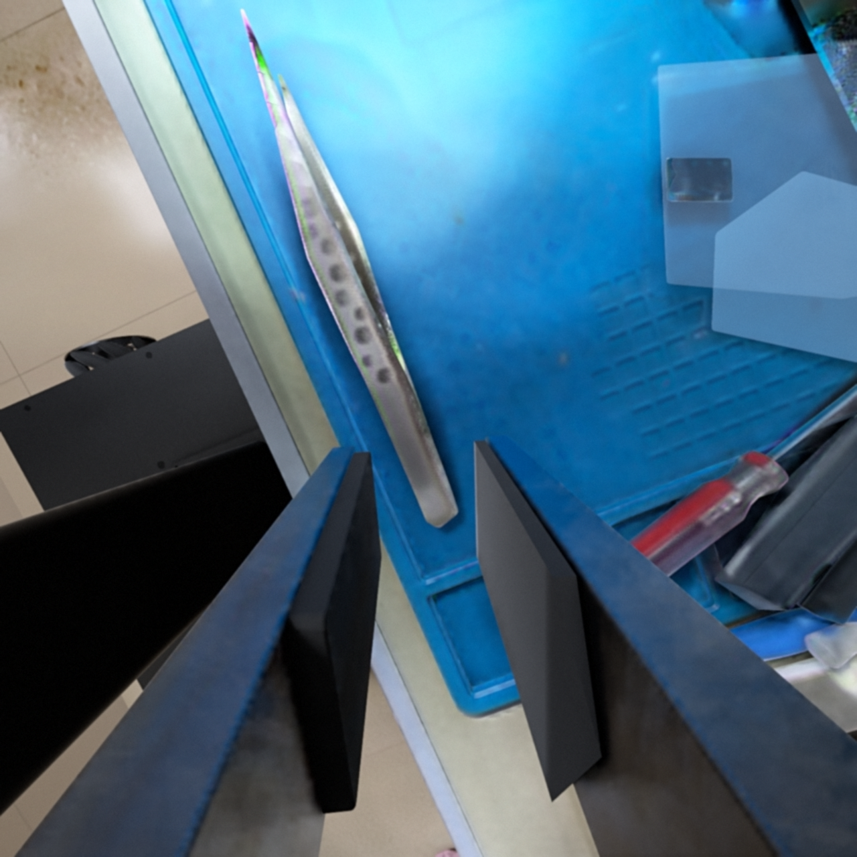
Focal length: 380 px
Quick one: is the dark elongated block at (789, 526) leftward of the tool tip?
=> No.
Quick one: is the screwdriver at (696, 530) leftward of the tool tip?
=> No.
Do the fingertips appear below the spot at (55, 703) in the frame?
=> No.
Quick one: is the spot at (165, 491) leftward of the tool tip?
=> Yes.
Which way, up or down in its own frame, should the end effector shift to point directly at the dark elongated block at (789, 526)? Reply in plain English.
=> For pointing at the dark elongated block at (789, 526), the required vertical shift in gripper coordinates is down.
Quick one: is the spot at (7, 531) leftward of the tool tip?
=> Yes.
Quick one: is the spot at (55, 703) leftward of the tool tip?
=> Yes.
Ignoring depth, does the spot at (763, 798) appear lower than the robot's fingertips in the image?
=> Yes.
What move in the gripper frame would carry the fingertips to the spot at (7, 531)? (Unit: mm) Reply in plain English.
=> The fingertips will meet the spot at (7, 531) after a gripper-frame move of 253 mm to the left, 92 mm down and 157 mm forward.
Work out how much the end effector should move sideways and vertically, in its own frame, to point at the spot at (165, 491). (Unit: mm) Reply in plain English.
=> In the tool frame, pointing the fingers straight at the spot at (165, 491) calls for a shift of 236 mm to the left and 123 mm down.
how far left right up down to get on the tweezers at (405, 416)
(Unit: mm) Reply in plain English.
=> To center the tweezers on the tool axis, the gripper moves 4 mm to the left and 8 mm up.
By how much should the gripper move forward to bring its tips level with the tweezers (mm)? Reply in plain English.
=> Measured along the approach axis, the fingertips are short of the tweezers by 38 mm.
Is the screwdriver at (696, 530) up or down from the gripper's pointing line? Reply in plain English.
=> For pointing at the screwdriver at (696, 530), the required vertical shift in the tool frame is down.
